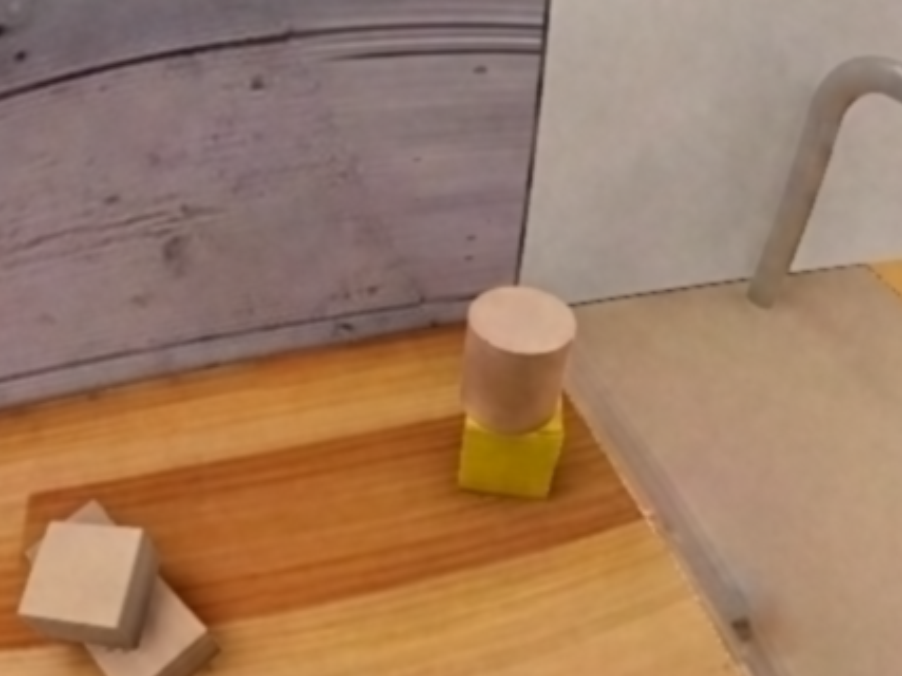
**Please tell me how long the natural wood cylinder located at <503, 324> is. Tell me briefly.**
around 40 mm

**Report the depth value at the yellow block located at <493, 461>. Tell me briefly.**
Approximately 168 mm.

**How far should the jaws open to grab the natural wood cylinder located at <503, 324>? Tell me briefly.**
About 26 mm, judging by the image.

